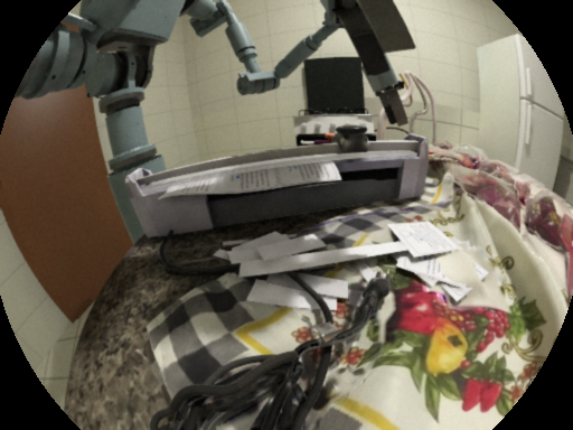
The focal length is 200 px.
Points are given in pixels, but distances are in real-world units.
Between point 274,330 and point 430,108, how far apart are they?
6.767 feet

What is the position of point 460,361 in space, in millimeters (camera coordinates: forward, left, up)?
(65, -100, -84)

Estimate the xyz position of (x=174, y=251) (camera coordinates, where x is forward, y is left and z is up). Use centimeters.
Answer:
(20.0, 12.4, -4.0)

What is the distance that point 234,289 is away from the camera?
143 millimetres

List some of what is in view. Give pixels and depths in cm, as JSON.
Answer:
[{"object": "white card offcut", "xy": [262, 287], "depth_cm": 14.6}, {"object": "coiled black cord", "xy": [227, 386], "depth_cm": 5.5}, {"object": "paper trimmer", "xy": [388, 159], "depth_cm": 21.6}, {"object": "white printed card sheet", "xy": [302, 173], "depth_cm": 19.5}]

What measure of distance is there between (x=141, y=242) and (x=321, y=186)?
9.49 inches

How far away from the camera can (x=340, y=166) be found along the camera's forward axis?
0.700 ft

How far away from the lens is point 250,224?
0.778 ft

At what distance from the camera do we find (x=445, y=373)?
2.45 inches

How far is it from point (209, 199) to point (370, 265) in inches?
7.00

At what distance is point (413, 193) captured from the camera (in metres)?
0.245

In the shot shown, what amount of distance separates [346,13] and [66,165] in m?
1.675

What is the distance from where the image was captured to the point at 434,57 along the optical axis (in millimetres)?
1085

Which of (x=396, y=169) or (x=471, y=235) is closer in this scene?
(x=471, y=235)

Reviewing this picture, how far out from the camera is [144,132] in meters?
0.385

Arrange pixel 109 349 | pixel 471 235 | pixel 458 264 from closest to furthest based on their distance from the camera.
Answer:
pixel 109 349 → pixel 458 264 → pixel 471 235

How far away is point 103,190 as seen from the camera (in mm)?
1109

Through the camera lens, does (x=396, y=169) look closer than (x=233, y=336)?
No
